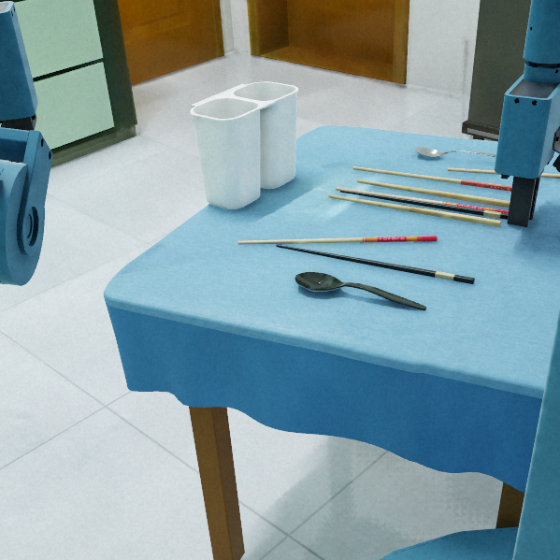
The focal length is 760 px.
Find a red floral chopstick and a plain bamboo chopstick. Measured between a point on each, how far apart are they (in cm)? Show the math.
Red floral chopstick: pixel (409, 238), depth ≈ 87.9 cm
Plain bamboo chopstick: pixel (421, 211), depth ≈ 93.7 cm
Gap across the image ≈ 5.0 cm
Depth gap = 93.7 − 87.9 = 5.8 cm
Straight-line distance = √(gap across the image² + depth gap²) = √(5.0² + 5.8²) = 7.7 cm
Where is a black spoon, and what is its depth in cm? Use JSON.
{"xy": [319, 284], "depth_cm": 81.4}
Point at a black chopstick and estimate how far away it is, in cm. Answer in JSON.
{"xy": [395, 199], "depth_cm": 97.1}
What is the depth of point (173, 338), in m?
0.819
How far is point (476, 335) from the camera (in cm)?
72.2
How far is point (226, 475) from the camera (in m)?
1.034
